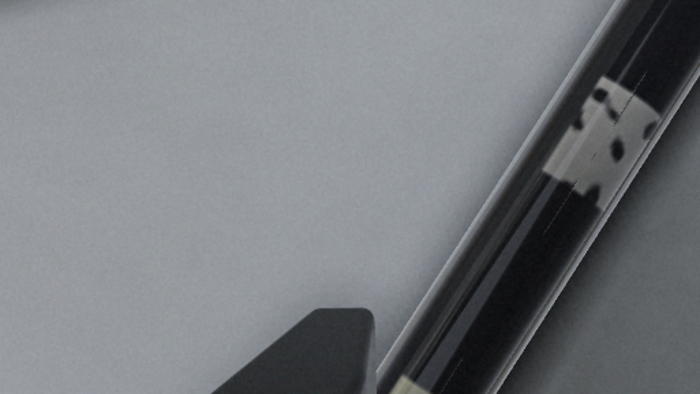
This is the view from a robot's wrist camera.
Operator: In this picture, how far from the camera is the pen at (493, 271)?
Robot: ~13.2 cm
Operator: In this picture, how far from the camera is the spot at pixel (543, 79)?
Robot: ~14.3 cm
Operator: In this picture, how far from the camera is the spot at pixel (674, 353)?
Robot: ~14.1 cm
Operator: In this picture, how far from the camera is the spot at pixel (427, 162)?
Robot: ~14.3 cm
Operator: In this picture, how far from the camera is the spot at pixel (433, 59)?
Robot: ~14.3 cm
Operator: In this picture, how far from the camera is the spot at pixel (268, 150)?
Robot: ~14.4 cm
